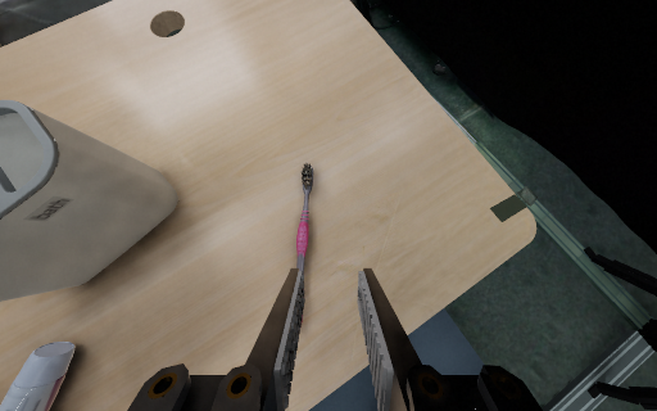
Query: Depth to the pink toothbrush near (x=300, y=236), please. [mm] Just the number.
Result: 211
Query: Compute the depth of the point at (x=59, y=226) in camera coordinates. [mm] Just the number.
Result: 144
Query: distance camera the point at (x=483, y=357)
[mm] Just the number.
Result: 724
Query: How far into the scene is the point at (x=80, y=31), counting from the camera (mm)? Just the number.
Result: 280
Query: how far the point at (x=80, y=31) from the point at (x=630, y=150)
[mm] Just the number.
Result: 1551
Query: the depth at the point at (x=298, y=279) (mm)? Just the number.
Result: 104
